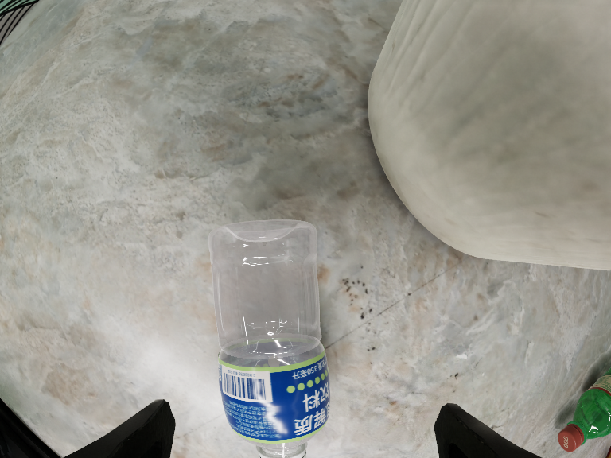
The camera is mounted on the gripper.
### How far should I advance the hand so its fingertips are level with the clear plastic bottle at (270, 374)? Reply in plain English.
For the fingertips to be even with the clear plastic bottle at (270, 374), the arm must advance 4.8 centimetres.

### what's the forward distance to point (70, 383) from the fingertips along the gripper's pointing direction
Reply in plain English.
Moving straight along its axis, the tool tip reaches the level of point (70, 383) after 7.1 centimetres.

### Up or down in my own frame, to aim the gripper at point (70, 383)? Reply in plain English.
For pointing at point (70, 383), the required vertical shift in gripper coordinates is down.

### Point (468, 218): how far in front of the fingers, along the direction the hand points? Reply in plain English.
The axial distance from the jaws to point (468, 218) is 8.6 centimetres.

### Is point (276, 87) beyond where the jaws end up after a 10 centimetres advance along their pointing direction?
Yes.

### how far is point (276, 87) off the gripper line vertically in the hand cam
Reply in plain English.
In gripper coordinates, the vertical delta from the gripper's pointing axis to point (276, 87) is 11.8 centimetres up.

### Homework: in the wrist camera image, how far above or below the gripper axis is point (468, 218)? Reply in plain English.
Looking through the wrist camera, the vertical separation between the gripper's forward line and point (468, 218) is 4.3 centimetres up.

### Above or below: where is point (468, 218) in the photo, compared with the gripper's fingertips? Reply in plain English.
In the photo, point (468, 218) is above the gripper's fingertips.

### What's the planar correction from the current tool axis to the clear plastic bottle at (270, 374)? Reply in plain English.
The in-plane displacement from the gripper axis to the clear plastic bottle at (270, 374) amounts to 1.7 centimetres left and 2.5 centimetres down.

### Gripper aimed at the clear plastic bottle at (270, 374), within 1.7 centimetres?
No.

